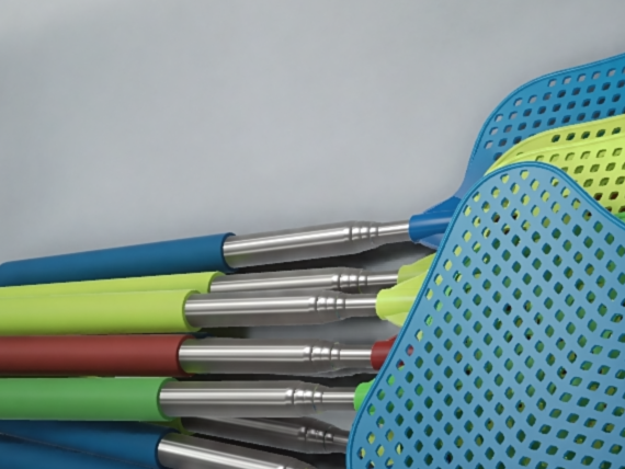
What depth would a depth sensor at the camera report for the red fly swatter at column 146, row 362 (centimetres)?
41.1 cm
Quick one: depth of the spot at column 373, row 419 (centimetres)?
35.1 cm
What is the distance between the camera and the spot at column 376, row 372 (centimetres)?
38.8 cm
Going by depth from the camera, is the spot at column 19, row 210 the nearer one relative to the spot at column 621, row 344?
no
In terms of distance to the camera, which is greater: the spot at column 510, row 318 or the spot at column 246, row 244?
the spot at column 246, row 244
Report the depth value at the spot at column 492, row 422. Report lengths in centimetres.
34.4 cm
